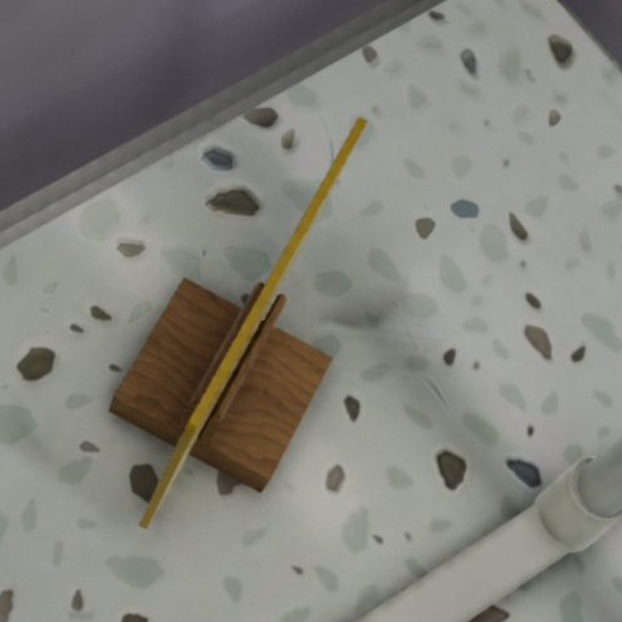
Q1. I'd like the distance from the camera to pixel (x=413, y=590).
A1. 26.3 in

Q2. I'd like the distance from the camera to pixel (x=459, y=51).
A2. 32.7 in

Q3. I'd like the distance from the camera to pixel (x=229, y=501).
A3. 27.0 in

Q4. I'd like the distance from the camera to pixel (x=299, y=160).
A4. 30.5 in

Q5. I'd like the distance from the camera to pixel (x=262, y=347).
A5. 27.6 in

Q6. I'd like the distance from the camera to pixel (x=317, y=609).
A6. 26.6 in

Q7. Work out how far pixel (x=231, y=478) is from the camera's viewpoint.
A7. 27.2 in

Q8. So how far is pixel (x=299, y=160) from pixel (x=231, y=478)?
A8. 7.0 in

